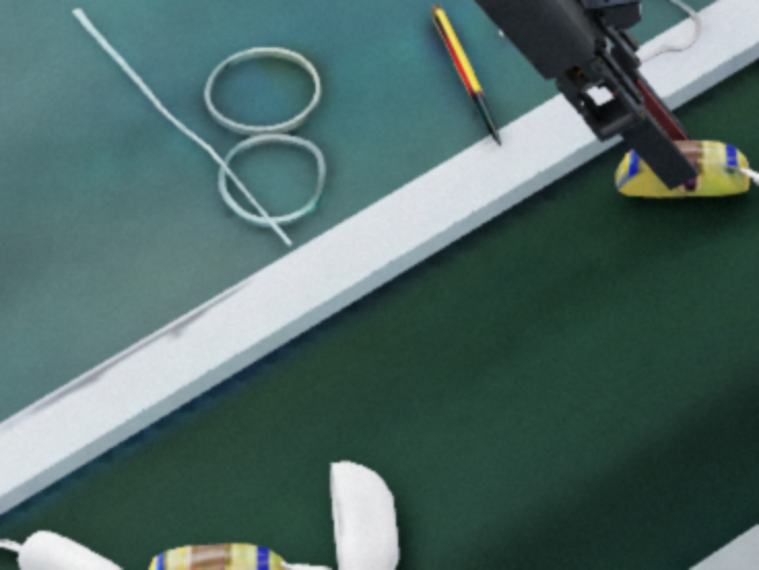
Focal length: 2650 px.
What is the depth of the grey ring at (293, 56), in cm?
192.5
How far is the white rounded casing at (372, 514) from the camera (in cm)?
175.2
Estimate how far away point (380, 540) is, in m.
1.66
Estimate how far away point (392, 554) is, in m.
1.66
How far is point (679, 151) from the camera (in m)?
1.79
